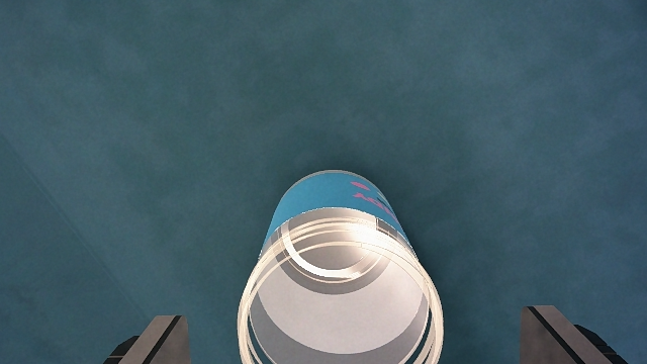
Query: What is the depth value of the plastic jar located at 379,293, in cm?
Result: The plastic jar located at 379,293 is at a depth of 16.0 centimetres.
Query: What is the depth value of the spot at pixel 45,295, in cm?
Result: The spot at pixel 45,295 is at a depth of 25.5 centimetres.
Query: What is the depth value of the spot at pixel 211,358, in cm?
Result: The spot at pixel 211,358 is at a depth of 26.1 centimetres.
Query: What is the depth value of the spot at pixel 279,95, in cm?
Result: The spot at pixel 279,95 is at a depth of 23.8 centimetres.
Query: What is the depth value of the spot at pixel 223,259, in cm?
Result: The spot at pixel 223,259 is at a depth of 25.2 centimetres.
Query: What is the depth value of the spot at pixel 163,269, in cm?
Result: The spot at pixel 163,269 is at a depth of 25.3 centimetres.
